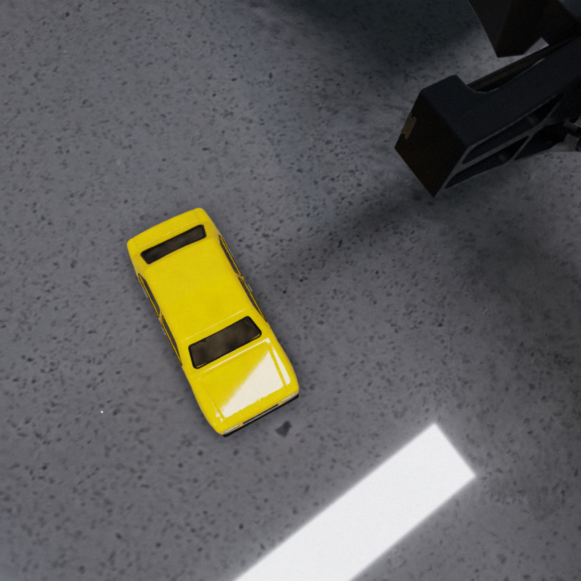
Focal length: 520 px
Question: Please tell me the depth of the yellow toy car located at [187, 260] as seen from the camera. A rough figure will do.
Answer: 9 in

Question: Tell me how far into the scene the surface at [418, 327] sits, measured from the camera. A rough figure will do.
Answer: 11 in

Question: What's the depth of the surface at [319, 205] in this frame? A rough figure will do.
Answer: 11 in

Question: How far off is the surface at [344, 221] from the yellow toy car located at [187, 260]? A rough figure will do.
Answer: 4 in

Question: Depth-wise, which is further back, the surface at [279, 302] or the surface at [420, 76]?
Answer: the surface at [420, 76]

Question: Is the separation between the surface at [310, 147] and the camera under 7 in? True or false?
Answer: false

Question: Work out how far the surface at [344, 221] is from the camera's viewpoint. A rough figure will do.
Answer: 11 in

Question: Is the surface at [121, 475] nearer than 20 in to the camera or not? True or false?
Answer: true

